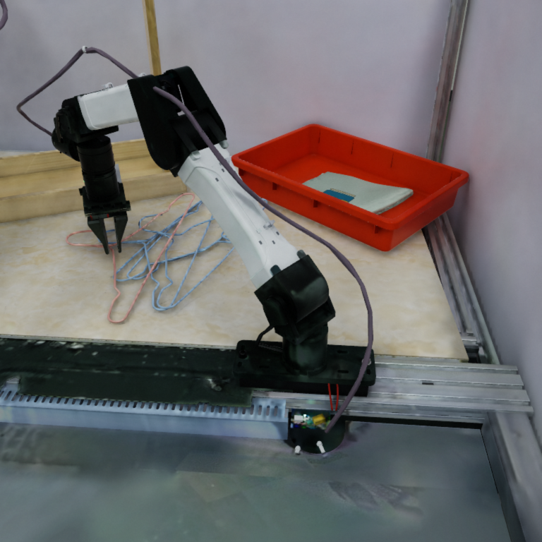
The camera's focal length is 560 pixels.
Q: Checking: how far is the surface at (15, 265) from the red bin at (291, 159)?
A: Looks like 687 mm.
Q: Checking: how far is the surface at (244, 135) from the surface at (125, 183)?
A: Looks like 375 mm.
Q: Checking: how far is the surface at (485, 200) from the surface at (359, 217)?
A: Looks like 241 mm.
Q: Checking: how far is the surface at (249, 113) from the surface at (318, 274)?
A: Looks like 798 mm.
